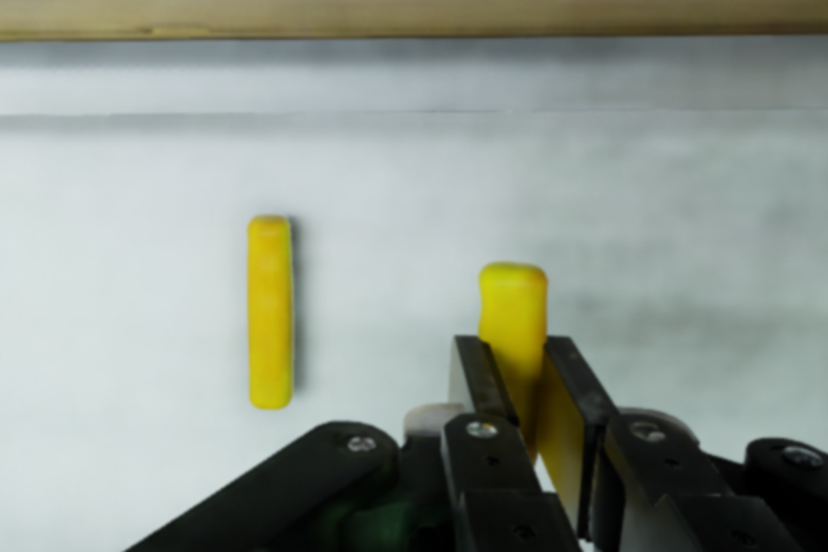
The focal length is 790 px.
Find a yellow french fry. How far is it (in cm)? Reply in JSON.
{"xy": [262, 281], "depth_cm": 21.8}
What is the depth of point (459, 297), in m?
0.23
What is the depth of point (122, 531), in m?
0.25
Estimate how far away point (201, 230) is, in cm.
22.9
